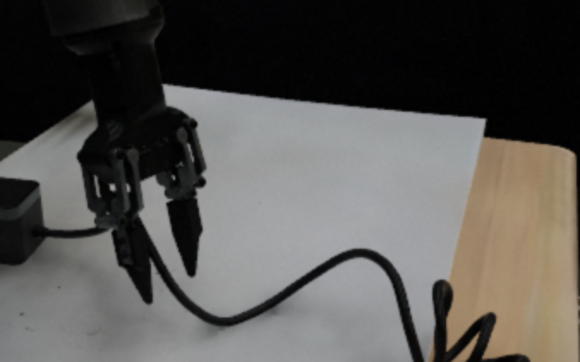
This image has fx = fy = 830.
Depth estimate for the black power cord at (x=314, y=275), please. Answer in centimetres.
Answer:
65.2 cm.
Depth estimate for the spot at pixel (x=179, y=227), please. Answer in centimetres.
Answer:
61.7 cm.
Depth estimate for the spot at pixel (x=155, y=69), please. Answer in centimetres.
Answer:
55.9 cm.
